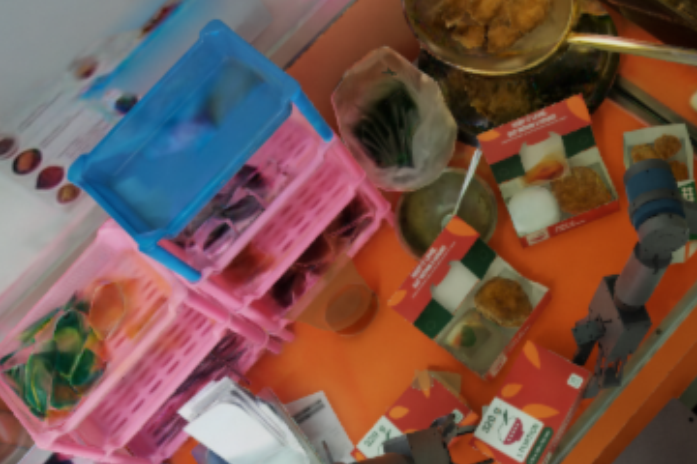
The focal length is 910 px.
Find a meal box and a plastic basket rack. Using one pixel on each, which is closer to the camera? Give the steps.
Meal box: pixel (541, 130), depth ≈ 146.7 cm
Plastic basket rack: pixel (198, 118), depth ≈ 126.8 cm
Compare the depths: 126.8 < 146.7
Closer to the camera: plastic basket rack
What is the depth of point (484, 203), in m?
1.554
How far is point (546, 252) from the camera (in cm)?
153.3
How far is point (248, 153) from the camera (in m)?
1.189
